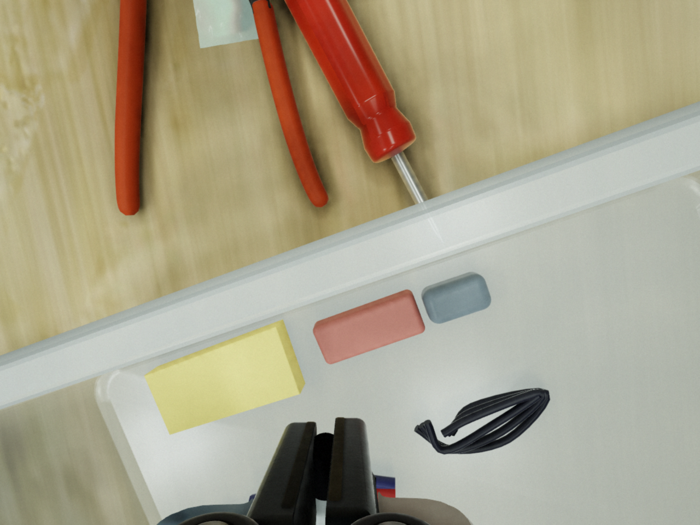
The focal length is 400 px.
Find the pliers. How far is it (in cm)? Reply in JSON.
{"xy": [126, 85], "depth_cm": 19.9}
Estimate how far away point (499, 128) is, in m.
0.20
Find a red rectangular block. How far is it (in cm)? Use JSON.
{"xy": [379, 324], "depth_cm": 19.8}
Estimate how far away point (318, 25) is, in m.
0.18
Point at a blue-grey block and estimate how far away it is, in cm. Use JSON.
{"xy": [438, 302], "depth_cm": 19.0}
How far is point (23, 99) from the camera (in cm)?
21.8
